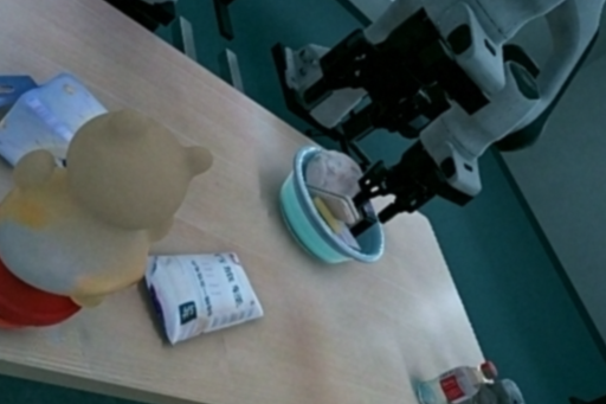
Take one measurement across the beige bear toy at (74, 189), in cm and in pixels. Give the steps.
Physical size ≈ 12.9 cm
Edges: (22, 157), (158, 241)
Apparent size = √((158 - 22)² + (241 - 157)²) = 160 px
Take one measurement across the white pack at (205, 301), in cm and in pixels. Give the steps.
Physical size ≈ 9.6 cm
Edges: (188, 254), (216, 329)
Apparent size = √((216 - 188)² + (329 - 254)²) = 80 px
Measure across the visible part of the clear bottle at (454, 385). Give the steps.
Physical size ≈ 11.2 cm
Edges: (421, 400), (482, 374)
Apparent size = √((482 - 421)² + (400 - 374)²) = 66 px
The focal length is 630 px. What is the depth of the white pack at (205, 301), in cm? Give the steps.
Distance = focal length · physical size / apparent size = 630 · 9.6 / 80 = 75.6 cm
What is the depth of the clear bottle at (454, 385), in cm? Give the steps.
Distance = focal length · physical size / apparent size = 630 · 11.2 / 66 = 106.9 cm
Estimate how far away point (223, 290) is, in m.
0.78
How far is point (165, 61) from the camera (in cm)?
103.6
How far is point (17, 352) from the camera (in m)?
0.55
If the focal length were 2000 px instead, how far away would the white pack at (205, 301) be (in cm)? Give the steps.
Distance = focal length · physical size / apparent size = 2000 · 9.6 / 80 = 240.0 cm
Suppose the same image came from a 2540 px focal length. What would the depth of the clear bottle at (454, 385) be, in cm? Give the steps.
Distance = focal length · physical size / apparent size = 2540 · 11.2 / 66 = 431.0 cm
